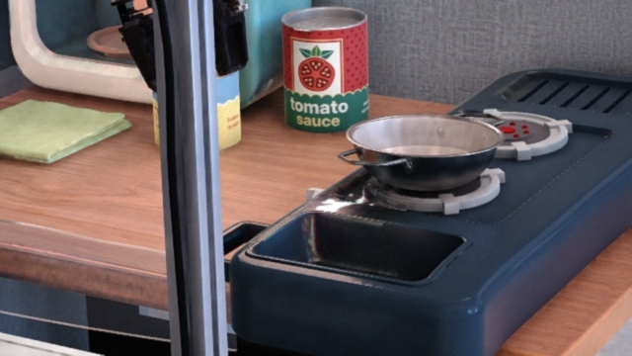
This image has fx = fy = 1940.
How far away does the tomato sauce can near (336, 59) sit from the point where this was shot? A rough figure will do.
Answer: 1.4 metres
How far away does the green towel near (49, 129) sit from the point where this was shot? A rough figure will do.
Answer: 1.5 metres
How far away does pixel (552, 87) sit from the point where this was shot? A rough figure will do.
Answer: 1.4 metres
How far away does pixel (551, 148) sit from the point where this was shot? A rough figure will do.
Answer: 1.3 metres
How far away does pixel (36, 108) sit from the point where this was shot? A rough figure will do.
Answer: 1.5 metres
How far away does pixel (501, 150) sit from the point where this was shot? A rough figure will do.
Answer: 1.3 metres
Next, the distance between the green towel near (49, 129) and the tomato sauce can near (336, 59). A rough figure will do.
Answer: 0.2 metres
